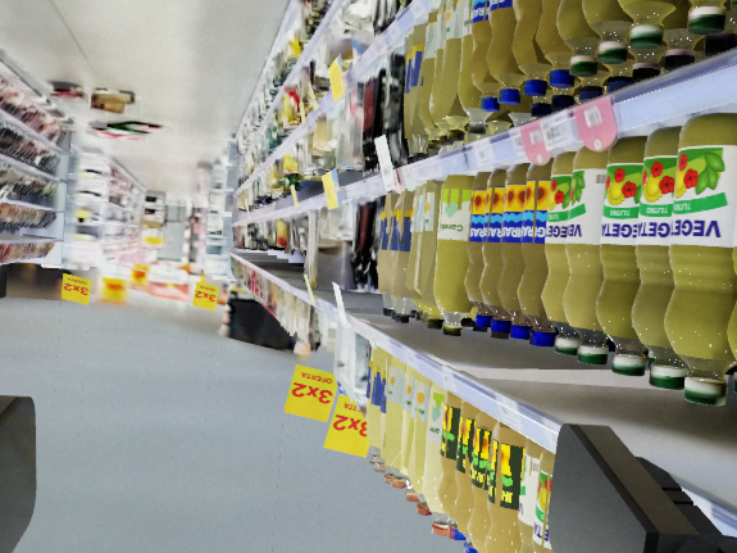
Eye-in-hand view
Q: Does the camera see point (412, 408) from a shorter distance than point (31, 501)?
A: No
Q: Let me know the depth of point (424, 71). Measure in m.
A: 1.82
Q: What's the z-distance of point (408, 127) from the camera, in m?
A: 2.00
